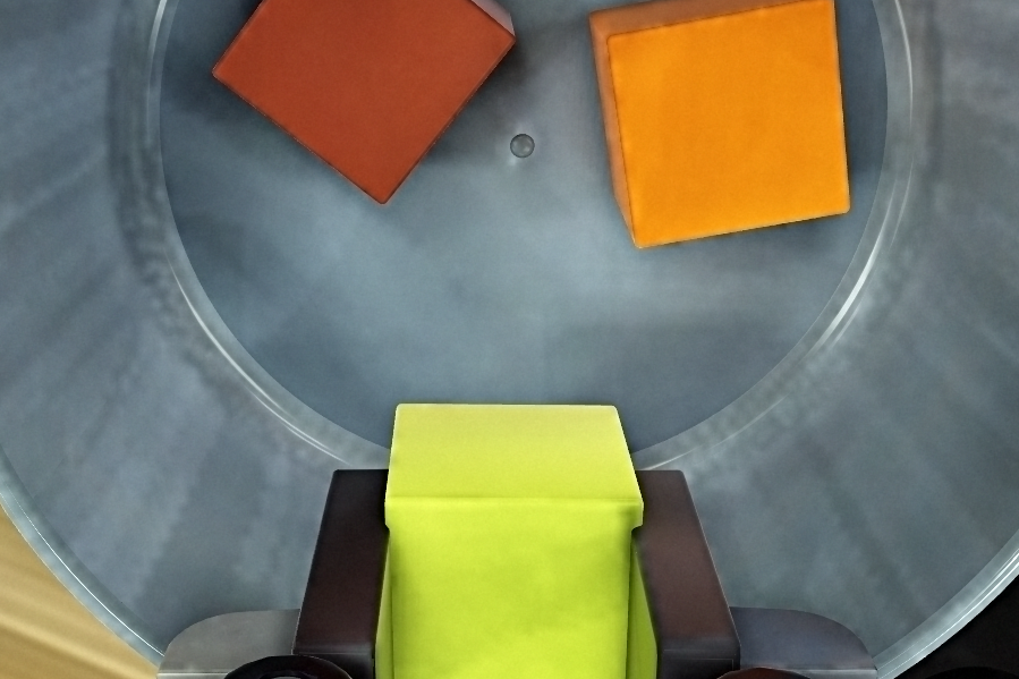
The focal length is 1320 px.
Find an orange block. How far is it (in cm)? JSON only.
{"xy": [678, 92], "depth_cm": 15.4}
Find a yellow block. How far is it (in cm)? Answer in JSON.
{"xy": [537, 510], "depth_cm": 13.2}
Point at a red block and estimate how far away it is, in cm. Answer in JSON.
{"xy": [307, 64], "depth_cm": 15.4}
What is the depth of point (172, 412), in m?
0.178
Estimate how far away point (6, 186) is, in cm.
14.5
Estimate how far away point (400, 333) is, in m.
0.193
